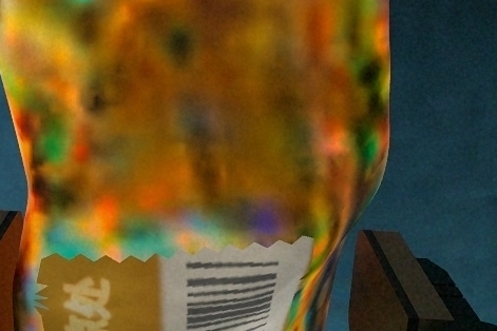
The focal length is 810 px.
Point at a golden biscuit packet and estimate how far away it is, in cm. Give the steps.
Location: (123, 57)
Endpoints: (12, 121), (389, 121)
Size in pixels = 389 − 12 = 377 px
Physical size ≈ 5.7 cm
Distance = focal length × physical size / size in pixels = 810 × 5.7 / 377 = 12.2 cm
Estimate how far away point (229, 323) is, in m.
0.126
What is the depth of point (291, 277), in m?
0.124
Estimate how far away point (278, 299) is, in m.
0.127
